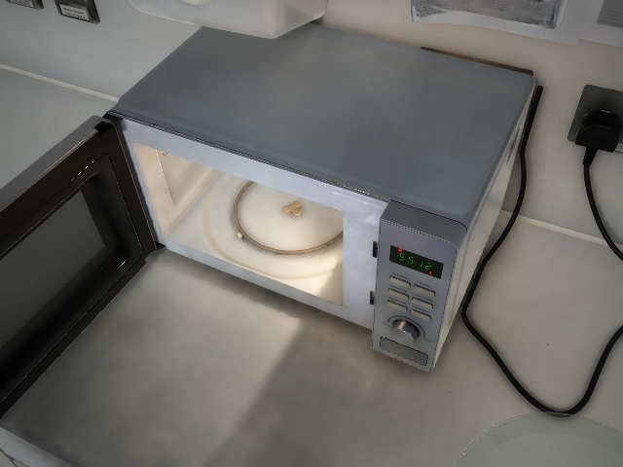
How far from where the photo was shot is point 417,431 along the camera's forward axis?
2.376ft

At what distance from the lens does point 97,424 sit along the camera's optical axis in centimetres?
74.4

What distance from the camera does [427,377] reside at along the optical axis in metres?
0.770

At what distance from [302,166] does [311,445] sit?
31.9 centimetres

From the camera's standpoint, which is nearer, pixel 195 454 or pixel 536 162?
pixel 195 454

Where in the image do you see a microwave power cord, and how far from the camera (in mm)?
(522, 191), 871 mm

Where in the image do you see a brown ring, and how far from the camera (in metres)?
(328, 243), 0.863 metres

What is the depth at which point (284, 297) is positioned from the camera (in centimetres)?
85.8

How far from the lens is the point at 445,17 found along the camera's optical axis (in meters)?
0.757

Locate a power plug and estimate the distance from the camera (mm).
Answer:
(595, 129), 757 mm

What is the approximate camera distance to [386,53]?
0.792 meters

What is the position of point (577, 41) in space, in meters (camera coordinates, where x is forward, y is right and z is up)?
(0.717, 0.305, 0.220)

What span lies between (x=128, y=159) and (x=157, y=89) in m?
0.096

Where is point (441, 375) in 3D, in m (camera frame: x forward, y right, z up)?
(0.771, 0.160, -0.175)

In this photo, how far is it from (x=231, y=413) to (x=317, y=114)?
0.368 meters

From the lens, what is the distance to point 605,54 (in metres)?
0.714

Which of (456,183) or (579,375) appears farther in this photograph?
(579,375)

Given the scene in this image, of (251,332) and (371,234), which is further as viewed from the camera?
(251,332)

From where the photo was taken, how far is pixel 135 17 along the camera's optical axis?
1.002 m

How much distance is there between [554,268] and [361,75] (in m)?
0.386
